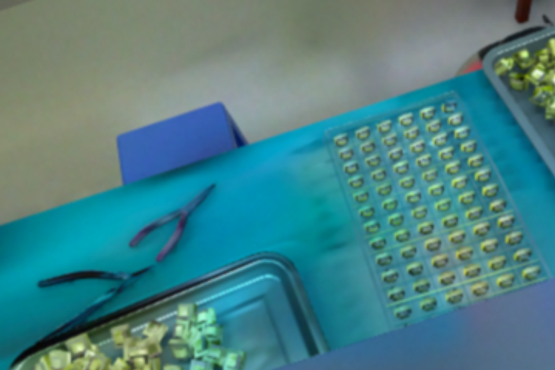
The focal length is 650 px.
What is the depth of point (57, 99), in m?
2.058
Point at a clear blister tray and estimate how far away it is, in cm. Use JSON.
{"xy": [489, 276], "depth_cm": 75.5}
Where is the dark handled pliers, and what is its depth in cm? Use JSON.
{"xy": [99, 301], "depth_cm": 83.1}
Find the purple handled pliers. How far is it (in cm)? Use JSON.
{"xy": [185, 211], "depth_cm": 88.2}
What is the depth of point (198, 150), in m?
1.280
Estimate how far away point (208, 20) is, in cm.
213.1
